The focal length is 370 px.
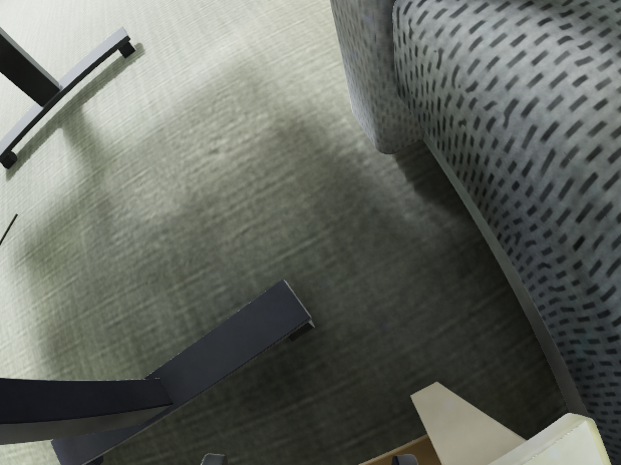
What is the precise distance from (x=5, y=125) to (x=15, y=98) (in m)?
0.132

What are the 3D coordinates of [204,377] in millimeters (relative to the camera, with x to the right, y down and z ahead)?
(-164, 226, 527)

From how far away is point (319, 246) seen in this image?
0.628m

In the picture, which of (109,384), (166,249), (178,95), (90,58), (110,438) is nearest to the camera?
(109,384)

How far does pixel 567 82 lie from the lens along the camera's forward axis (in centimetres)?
18.4

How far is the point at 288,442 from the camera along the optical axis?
536 millimetres

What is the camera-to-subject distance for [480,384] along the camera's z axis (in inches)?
19.85

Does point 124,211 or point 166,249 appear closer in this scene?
point 166,249

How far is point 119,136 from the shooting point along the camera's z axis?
2.686 ft

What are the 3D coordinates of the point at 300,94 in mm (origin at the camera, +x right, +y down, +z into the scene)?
(-21, -289, 737)

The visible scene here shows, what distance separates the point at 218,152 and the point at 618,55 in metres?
0.695

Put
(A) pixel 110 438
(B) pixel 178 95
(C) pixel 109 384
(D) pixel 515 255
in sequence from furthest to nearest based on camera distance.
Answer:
(B) pixel 178 95
(A) pixel 110 438
(C) pixel 109 384
(D) pixel 515 255

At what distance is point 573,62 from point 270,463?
649 mm

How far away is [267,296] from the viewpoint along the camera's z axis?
0.548 meters

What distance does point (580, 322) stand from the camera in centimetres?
21.8

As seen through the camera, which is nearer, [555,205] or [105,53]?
[555,205]

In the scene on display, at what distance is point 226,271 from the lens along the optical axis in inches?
25.55

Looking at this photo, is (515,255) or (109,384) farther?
(109,384)

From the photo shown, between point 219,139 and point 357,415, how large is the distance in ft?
1.938

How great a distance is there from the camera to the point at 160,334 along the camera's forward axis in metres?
0.637

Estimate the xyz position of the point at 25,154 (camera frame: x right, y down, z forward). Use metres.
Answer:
(-0.906, -0.234, 0.911)

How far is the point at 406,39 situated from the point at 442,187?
371mm

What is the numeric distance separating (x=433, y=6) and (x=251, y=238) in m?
0.500
